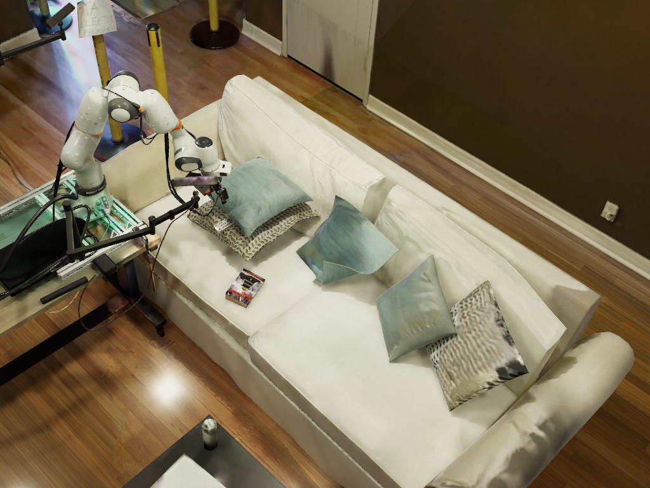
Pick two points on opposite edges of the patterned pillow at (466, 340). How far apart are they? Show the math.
True size ≈ 38.1 cm
Opposite edges: (452, 306), (488, 390)
Size in pixels = √((488 − 452)² + (390 − 306)²) = 91 px
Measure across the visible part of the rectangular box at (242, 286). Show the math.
True size ≈ 11.5 cm
Opposite edges: (234, 281), (255, 295)
Size in pixels = √((255 − 234)² + (295 − 281)²) = 25 px
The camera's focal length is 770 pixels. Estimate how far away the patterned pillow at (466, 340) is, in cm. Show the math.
Distance = focal length × true size / size in pixels = 770 × 38.1 / 91 = 322.4 cm
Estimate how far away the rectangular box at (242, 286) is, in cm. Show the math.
Distance = focal length × true size / size in pixels = 770 × 11.5 / 25 = 354.2 cm
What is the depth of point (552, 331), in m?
2.981
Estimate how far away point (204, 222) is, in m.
3.581
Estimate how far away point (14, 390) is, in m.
3.582
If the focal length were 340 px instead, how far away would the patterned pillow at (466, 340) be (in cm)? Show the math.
Distance = focal length × true size / size in pixels = 340 × 38.1 / 91 = 142.4 cm
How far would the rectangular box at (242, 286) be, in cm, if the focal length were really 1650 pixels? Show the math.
Distance = focal length × true size / size in pixels = 1650 × 11.5 / 25 = 759.0 cm
